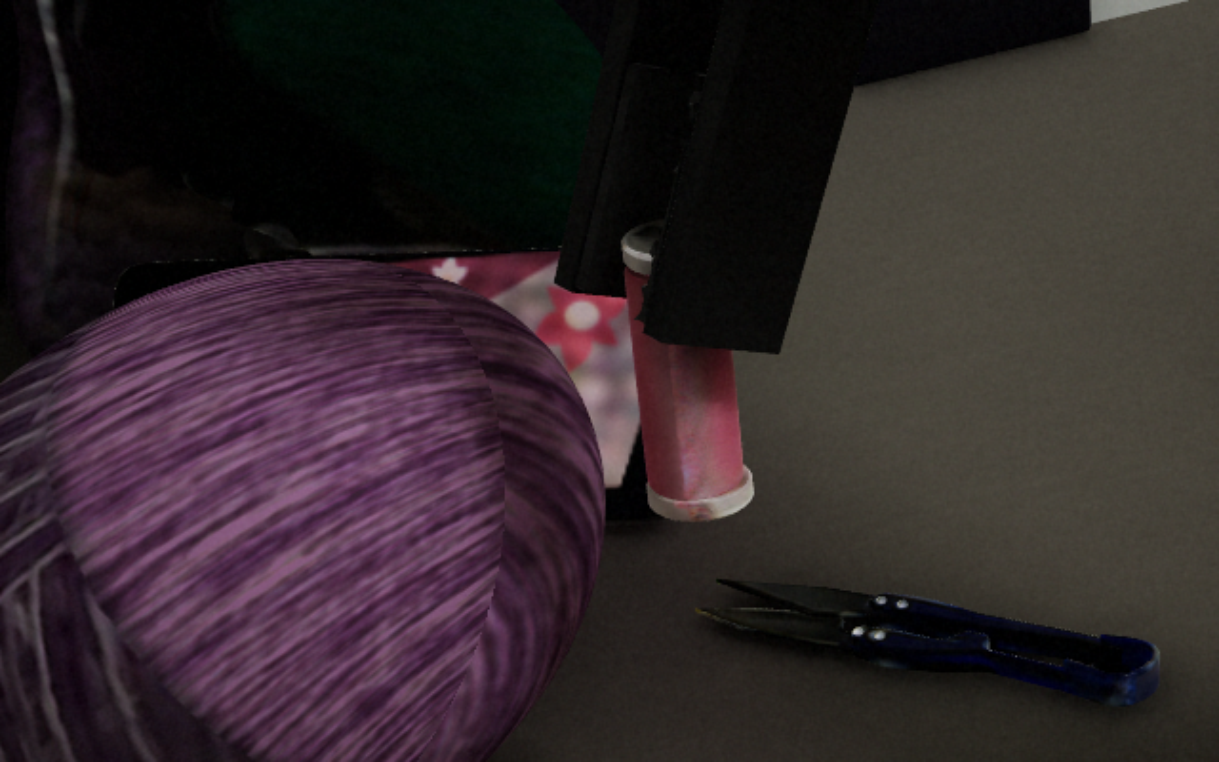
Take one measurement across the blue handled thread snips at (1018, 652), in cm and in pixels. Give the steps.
Physical size ≈ 9.7 cm
Edge pixels: (775, 609), (1159, 677)
Size in the image = √((1159 − 775)² + (677 − 609)²) = 390 px
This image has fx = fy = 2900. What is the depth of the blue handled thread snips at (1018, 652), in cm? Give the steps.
Distance = focal length × physical size / size in the image = 2900 × 9.7 / 390 = 72.1 cm
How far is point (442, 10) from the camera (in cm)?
81.6
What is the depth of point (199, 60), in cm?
76.2
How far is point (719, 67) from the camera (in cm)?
53.3
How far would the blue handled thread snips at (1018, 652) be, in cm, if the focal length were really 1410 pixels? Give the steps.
Distance = focal length × physical size / size in the image = 1410 × 9.7 / 390 = 35.1 cm
